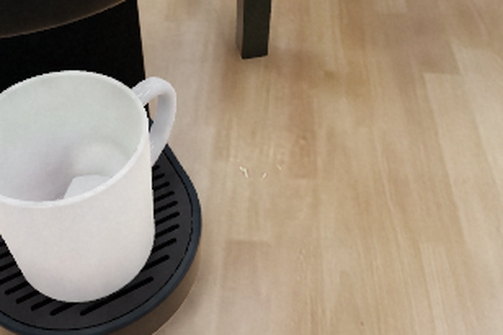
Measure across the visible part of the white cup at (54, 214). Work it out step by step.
Real size ≈ 9.9 cm
Endpoints: (41, 292), (79, 72)
Size in the image = sqrt((79 - 41)^2 + (292 - 72)^2) = 223 px
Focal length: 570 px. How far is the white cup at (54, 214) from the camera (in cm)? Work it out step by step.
Distance = focal length * real size / size in the image = 570 * 9.9 / 223 = 25.3 cm
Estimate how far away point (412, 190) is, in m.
0.343
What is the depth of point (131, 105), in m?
0.247
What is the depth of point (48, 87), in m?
0.256
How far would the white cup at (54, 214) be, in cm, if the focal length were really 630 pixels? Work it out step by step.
Distance = focal length * real size / size in the image = 630 * 9.9 / 223 = 28.0 cm
